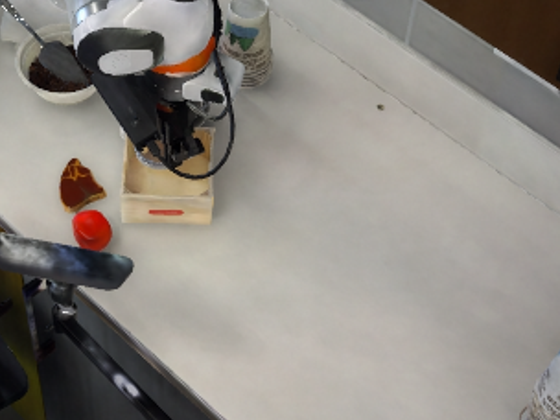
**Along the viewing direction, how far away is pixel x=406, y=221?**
2.00 m from the camera.

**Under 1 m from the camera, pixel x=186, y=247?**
No

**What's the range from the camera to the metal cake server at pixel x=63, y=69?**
The depth is 2.11 m.

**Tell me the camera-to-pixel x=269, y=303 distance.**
1.91 m or so.

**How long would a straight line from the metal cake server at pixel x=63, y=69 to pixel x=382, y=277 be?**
It comes to 0.60 m.

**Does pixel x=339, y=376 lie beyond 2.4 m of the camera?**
No

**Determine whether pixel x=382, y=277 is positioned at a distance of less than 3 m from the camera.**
Yes

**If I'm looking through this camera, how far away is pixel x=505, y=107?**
2.00 m, roughly.

